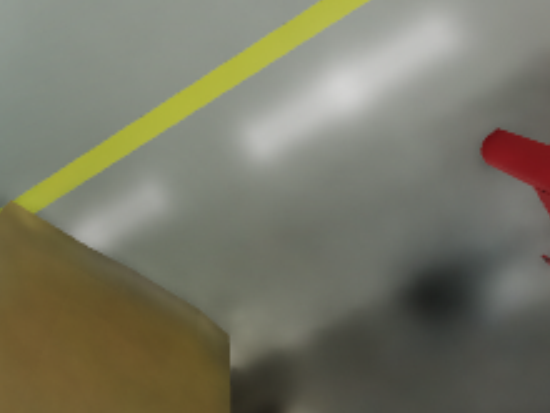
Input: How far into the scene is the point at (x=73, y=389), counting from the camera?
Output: 742mm, roughly.
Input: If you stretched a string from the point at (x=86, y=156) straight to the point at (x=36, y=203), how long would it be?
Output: Estimated: 138mm.
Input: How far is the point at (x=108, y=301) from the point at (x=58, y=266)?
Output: My estimate is 109mm.
